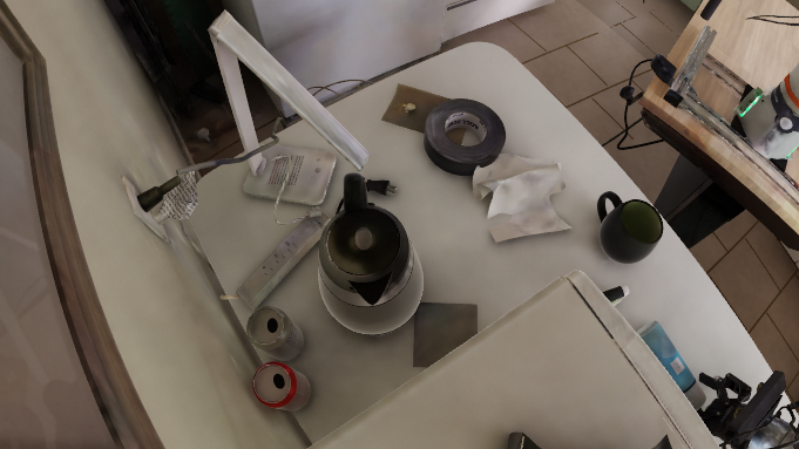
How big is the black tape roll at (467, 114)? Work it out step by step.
Physical size ≈ 15.5 cm
Edge pixels: (423, 137), (505, 137)
Size in pixels = 505 - 423 = 82 px
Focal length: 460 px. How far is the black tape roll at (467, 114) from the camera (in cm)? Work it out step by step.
Distance from the camera = focal length × physical size / size in pixels = 460 × 15.5 / 82 = 87.0 cm
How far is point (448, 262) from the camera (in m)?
0.80
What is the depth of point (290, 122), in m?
1.73
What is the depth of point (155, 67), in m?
1.36
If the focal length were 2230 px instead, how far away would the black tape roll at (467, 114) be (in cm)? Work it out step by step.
Distance from the camera = focal length × physical size / size in pixels = 2230 × 15.5 / 82 = 421.5 cm
